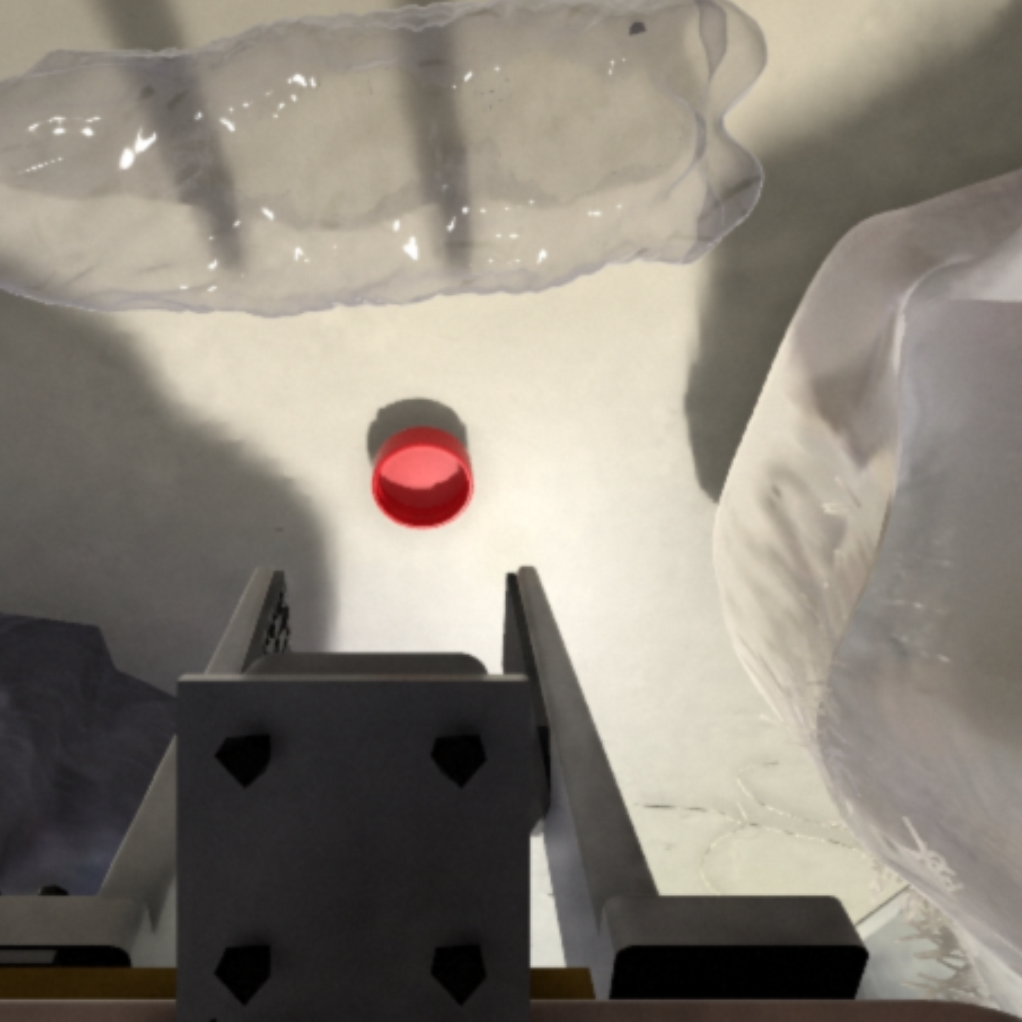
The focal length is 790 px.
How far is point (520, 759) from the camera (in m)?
0.06
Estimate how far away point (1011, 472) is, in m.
0.23
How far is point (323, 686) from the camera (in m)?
0.06
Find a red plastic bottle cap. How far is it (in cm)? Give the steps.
Position in the image: (423, 472)
Edges: (423, 426), (423, 529)
Size in the image = 529 - 426 = 103 px
Physical size ~ 3.3 cm
Depth = focal length * physical size / size in the image = 790 * 3.3 / 103 = 25.3 cm
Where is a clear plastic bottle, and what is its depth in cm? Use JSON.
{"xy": [134, 186], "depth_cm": 15.2}
